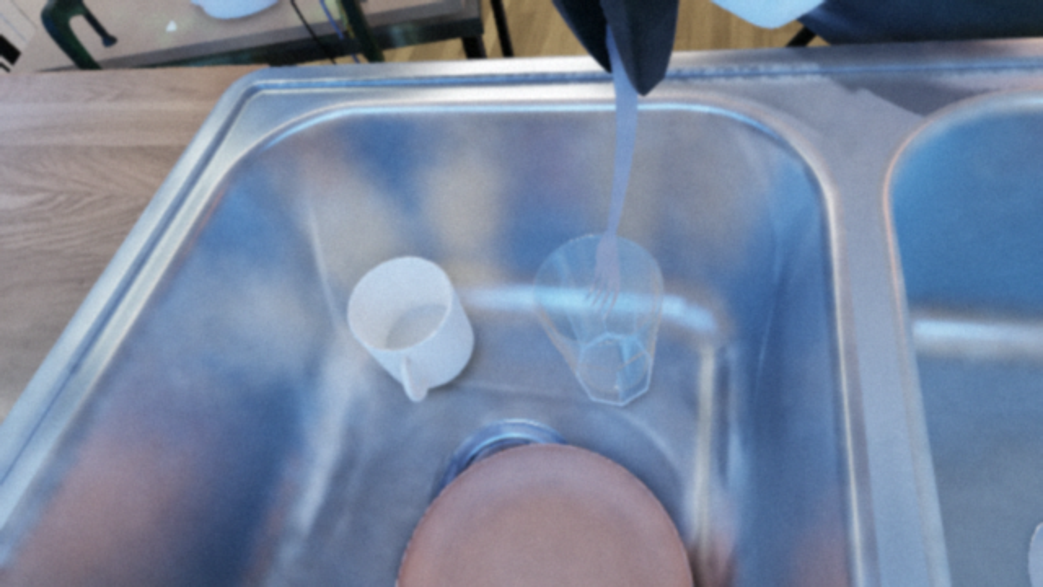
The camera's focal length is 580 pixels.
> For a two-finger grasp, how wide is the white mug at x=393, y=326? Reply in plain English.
I'd put it at 10.8 cm.
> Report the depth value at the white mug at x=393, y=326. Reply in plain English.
Approximately 50.6 cm.
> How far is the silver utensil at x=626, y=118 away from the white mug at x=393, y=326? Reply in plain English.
Straight line: 31.2 cm.
